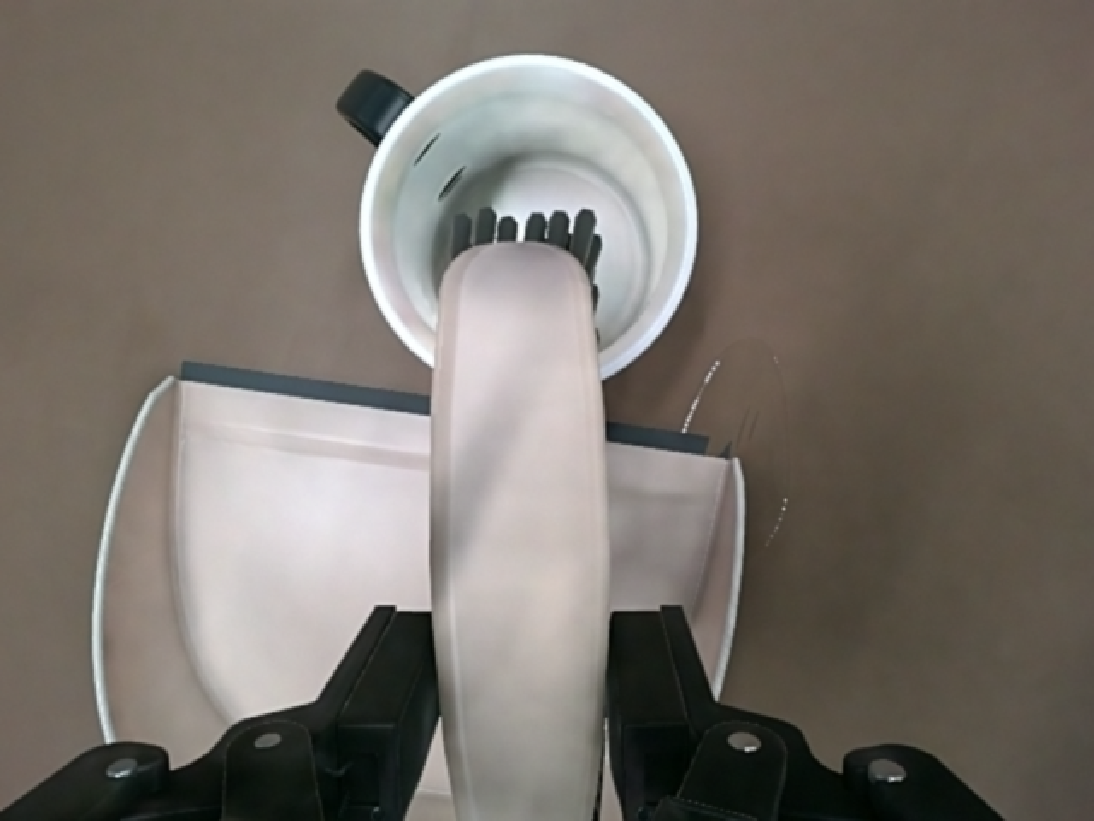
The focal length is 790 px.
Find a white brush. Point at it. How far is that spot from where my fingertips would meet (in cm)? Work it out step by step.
Where the fingertips would meet: at (527, 647), depth ≈ 17.4 cm
White brush: at (511, 372), depth ≈ 15.5 cm
Ahead = object depth - fingertip depth = 15.5 - 17.4 = -1.9 cm
Right of the fingertips ≈ -0.3 cm
Down from the fingertips ≈ -6.0 cm
Distance = √(ahead² + right² + down²) = √((-1.9)² + (-0.3)² + (-6.0)²) = 6.3 cm
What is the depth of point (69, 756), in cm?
32.4
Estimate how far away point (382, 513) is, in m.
0.31
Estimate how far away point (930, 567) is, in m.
0.31
